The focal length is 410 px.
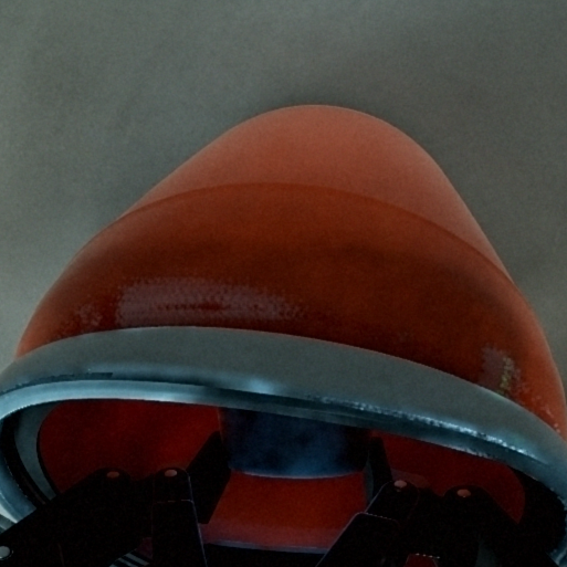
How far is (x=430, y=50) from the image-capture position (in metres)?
0.189

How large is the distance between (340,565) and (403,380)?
0.052m

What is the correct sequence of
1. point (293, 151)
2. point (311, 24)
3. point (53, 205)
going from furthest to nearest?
point (53, 205) > point (311, 24) > point (293, 151)

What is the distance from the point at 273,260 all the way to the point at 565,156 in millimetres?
238

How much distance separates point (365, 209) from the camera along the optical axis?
2.97 inches

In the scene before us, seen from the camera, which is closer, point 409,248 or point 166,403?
point 409,248

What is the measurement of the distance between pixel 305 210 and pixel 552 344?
0.305 meters

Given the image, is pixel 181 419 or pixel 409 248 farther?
pixel 181 419

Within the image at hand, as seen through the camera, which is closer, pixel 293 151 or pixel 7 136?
pixel 293 151

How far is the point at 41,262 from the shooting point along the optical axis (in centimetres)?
30.6

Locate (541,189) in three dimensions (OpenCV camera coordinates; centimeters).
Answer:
(16.1, -6.4, 21.7)

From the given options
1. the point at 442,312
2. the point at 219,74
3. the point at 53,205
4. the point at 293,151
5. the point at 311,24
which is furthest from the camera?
the point at 53,205

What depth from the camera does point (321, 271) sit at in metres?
0.060

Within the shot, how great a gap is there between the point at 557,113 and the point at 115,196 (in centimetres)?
29.2

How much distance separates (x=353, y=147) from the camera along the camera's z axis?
0.117 meters

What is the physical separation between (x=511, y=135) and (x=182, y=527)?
24.9 centimetres

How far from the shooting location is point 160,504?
0.298ft

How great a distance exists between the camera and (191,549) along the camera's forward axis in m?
0.073

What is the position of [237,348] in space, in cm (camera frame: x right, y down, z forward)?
(-0.5, 0.7, 4.6)

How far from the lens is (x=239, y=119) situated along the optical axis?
22.8 cm

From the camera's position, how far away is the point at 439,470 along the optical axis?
0.166 m

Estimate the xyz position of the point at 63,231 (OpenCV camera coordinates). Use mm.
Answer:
(-173, -43, 287)

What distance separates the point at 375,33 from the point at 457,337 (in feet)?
0.647
